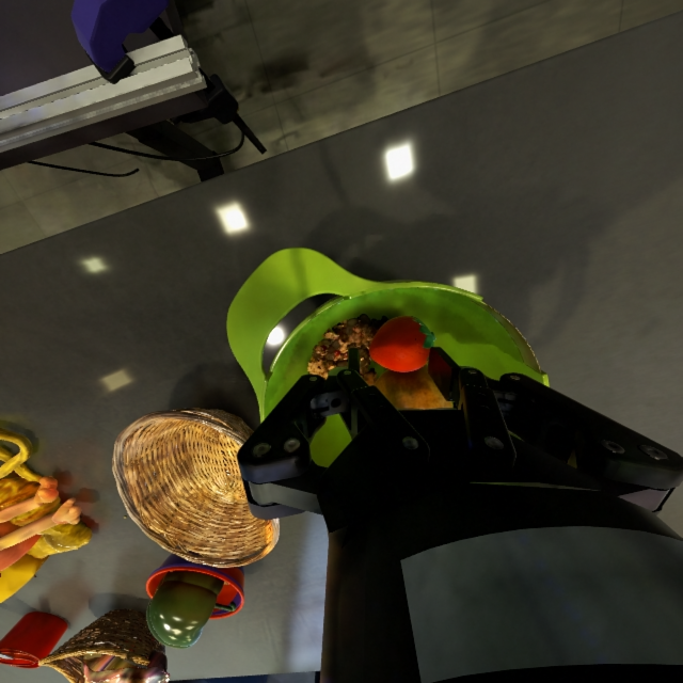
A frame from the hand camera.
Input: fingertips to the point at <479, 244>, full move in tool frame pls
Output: Right 7.7 cm, then up 8.0 cm, then forward 5.6 cm.
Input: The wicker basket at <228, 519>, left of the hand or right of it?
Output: Left.
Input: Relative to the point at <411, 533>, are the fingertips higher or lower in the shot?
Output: Higher.
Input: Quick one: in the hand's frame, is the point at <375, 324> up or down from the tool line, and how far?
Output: Up 1.5 cm.
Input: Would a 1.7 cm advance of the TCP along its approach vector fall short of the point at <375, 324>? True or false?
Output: True.
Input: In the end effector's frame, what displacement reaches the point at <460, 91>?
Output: Right 4.2 cm, then up 17.9 cm, then forward 5.5 cm.
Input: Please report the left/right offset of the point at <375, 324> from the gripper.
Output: Left 1.0 cm.
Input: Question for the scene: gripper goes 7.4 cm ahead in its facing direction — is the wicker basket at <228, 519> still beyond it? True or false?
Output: False.
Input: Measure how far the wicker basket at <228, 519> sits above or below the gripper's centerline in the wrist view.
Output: Down 25.3 cm.
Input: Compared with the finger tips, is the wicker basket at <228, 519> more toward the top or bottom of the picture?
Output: Bottom.
